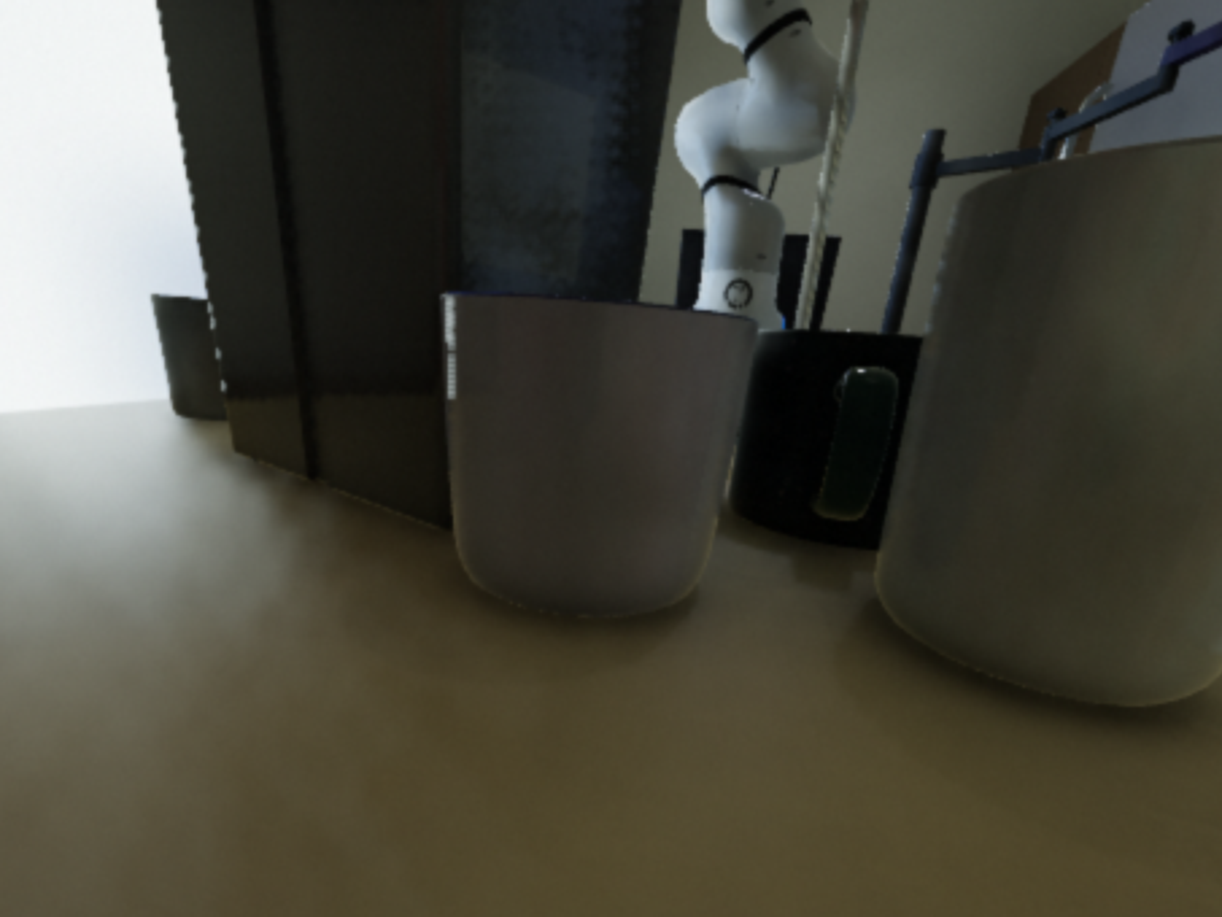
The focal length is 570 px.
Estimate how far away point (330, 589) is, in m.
0.169
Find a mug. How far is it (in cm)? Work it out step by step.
Location: (608, 387)
Opposite edges: (576, 614), (600, 299)
Size in the image = sqrt((600 - 576)^2 + (614 - 299)^2) = 316 px
Real size ≈ 8.2 cm
Depth = focal length * real size / size in the image = 570 * 8.2 / 316 = 14.8 cm
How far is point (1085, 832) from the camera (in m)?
0.101
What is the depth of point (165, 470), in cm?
27.9
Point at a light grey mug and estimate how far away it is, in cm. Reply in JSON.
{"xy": [1190, 330], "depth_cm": 11.0}
